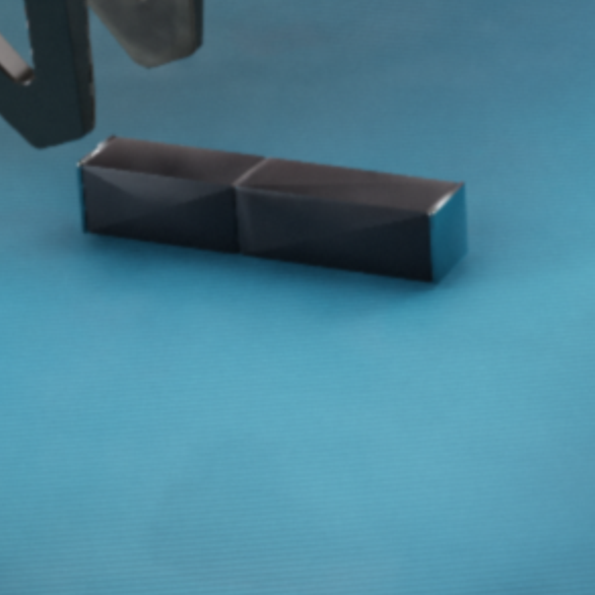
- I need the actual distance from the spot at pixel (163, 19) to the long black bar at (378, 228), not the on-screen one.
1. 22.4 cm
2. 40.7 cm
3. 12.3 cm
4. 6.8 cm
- 4
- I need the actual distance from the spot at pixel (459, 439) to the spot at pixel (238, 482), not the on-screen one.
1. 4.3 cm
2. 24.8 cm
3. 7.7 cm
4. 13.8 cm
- 1
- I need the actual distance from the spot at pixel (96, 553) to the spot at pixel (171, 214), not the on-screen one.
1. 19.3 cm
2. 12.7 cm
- 2
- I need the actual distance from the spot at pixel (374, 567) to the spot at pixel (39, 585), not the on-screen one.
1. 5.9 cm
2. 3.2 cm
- 1
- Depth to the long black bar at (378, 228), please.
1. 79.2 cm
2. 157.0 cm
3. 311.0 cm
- 1
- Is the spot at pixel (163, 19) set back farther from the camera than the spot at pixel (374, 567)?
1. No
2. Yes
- 2
